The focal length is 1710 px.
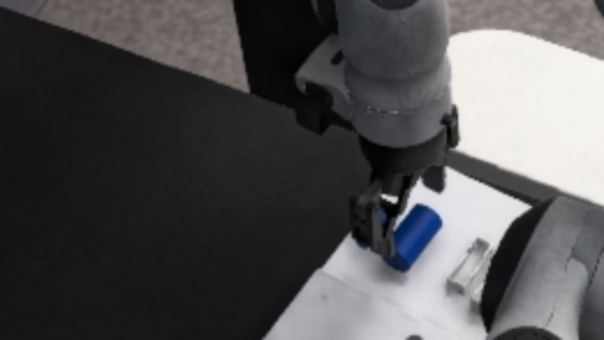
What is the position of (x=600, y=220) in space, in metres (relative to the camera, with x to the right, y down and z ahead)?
(0.204, 0.035, 1.162)

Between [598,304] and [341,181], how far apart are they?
0.551 m

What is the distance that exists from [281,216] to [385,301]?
14.5cm

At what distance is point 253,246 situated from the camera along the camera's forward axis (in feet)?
5.335

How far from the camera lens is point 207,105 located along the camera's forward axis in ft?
5.696

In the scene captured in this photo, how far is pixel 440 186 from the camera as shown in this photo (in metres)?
1.566

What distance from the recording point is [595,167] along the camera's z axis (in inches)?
89.42

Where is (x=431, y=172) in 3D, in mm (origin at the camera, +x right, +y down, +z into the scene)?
(118, 2, 1558)

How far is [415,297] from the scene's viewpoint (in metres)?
1.566

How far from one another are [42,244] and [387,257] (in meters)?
0.341

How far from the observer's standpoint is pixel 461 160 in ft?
7.546

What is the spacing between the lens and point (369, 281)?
1582mm

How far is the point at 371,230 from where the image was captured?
1.467 metres

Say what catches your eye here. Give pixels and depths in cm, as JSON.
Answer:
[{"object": "blue thick cylinder", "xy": [408, 232], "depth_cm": 157.0}]
